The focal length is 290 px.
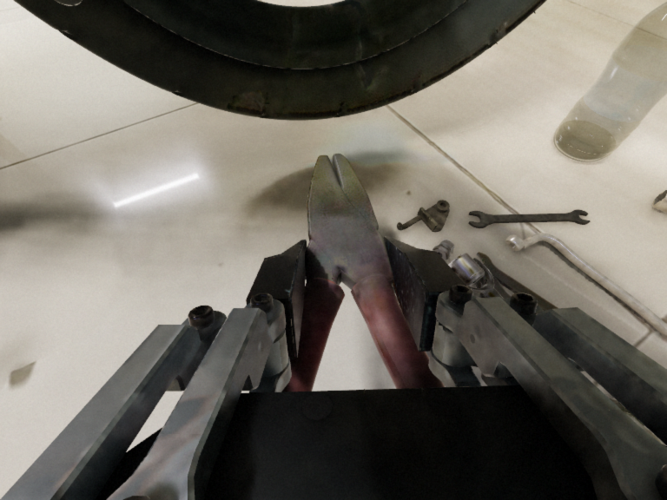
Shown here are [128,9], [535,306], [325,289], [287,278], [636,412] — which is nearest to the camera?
[636,412]

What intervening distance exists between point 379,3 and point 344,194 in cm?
19.9

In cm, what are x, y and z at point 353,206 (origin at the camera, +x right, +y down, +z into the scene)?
(0.9, -2.0, 13.5)

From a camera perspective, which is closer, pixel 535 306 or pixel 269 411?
pixel 269 411

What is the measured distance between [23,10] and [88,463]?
0.91 meters

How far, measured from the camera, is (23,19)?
54.1 centimetres

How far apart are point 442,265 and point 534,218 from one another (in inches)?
10.27

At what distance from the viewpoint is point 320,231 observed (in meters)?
0.13

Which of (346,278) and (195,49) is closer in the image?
(346,278)

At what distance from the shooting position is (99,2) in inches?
7.47

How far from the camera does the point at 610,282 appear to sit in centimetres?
24.1

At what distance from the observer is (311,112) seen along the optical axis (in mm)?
270

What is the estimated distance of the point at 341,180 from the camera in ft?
0.47

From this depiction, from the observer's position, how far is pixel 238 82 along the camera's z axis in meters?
0.24

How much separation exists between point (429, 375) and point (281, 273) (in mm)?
58

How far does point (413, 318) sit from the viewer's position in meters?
0.09

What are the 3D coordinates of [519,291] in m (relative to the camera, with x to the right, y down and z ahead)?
(0.160, 0.035, 0.250)
